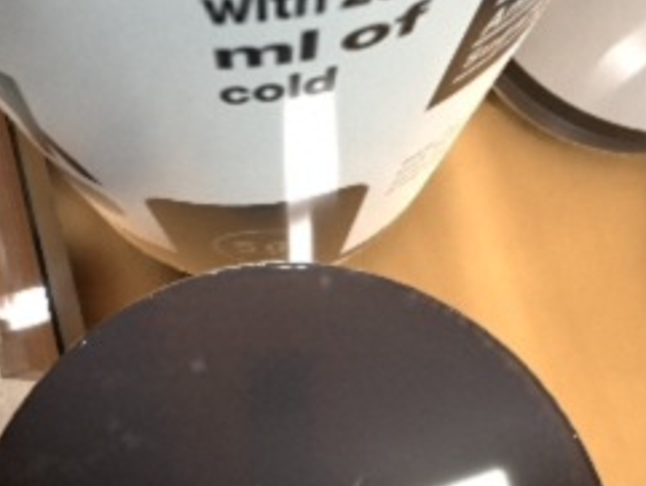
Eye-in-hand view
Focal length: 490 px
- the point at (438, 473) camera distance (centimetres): 6
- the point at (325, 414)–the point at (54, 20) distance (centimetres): 6
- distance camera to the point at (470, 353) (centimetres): 7
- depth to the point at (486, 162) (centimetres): 23
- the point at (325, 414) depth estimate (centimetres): 7
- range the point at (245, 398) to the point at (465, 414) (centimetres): 3
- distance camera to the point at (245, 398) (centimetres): 7
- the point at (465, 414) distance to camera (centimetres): 7
